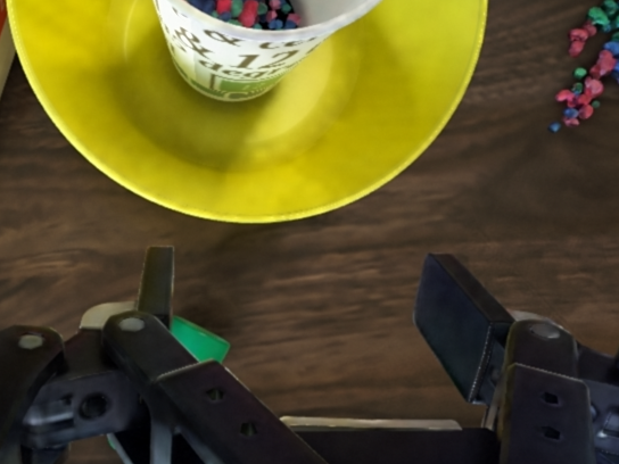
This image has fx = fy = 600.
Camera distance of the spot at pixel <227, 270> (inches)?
10.9 inches.
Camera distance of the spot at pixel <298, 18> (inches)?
10.7 inches.
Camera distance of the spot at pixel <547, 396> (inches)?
4.1 inches.
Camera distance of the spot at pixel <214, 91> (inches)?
10.3 inches.
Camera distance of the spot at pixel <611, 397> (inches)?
5.0 inches.
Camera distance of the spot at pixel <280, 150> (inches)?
11.1 inches.
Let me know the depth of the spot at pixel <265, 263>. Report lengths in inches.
11.1 inches.
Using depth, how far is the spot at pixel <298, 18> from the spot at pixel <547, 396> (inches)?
8.3 inches.
